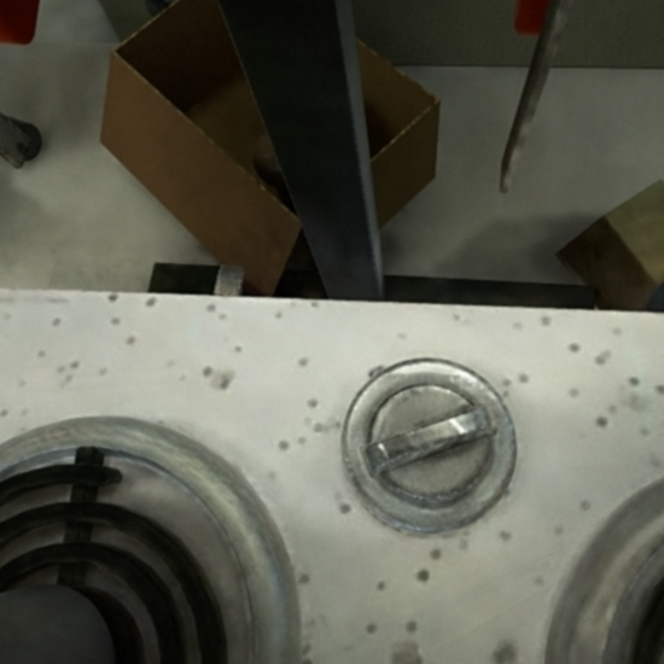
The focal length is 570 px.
Measured point to point, the stove knob seen at (x=453, y=435) and the spot at (x=379, y=249) are 47.8 cm apart.
The stove knob seen at (x=453, y=435) is at a depth of 15.7 cm.
Given the spot at (x=379, y=249) and the spot at (x=333, y=199), the farther one from the lens is the spot at (x=379, y=249).
A string stretched from the spot at (x=333, y=199) to the spot at (x=552, y=157) would measure 49.9 cm.
